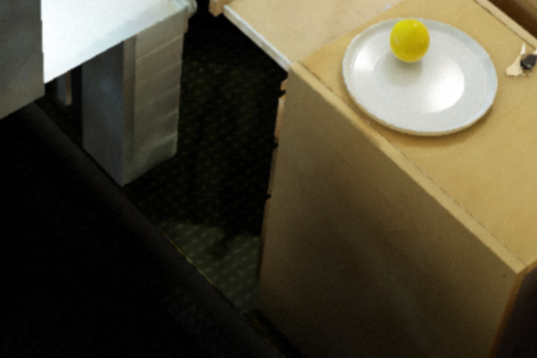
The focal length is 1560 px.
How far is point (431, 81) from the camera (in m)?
2.683
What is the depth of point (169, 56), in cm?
301.7
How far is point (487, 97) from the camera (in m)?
2.661
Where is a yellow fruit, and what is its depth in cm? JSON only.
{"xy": [416, 33], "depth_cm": 266.0}
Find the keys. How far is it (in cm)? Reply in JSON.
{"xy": [512, 70], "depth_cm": 271.3}
